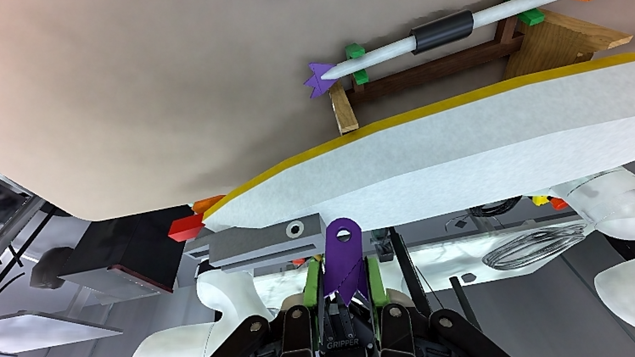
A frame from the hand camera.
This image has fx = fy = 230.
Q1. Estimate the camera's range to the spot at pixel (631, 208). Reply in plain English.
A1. That's 424 mm.

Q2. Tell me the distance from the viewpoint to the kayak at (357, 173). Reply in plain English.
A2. Roughly 219 mm from the viewpoint.

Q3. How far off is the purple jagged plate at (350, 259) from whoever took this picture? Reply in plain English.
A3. About 147 mm.

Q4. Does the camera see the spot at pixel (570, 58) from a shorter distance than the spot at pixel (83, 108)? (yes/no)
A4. yes

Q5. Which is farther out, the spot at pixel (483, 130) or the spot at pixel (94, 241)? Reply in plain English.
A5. The spot at pixel (94, 241) is the more distant one.

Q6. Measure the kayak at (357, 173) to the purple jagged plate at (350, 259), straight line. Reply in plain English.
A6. Approximately 93 mm.

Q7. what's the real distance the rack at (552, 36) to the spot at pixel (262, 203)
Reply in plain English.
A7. Roughly 338 mm.

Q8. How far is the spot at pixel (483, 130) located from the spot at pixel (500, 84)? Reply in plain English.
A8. Best guess: 50 mm.

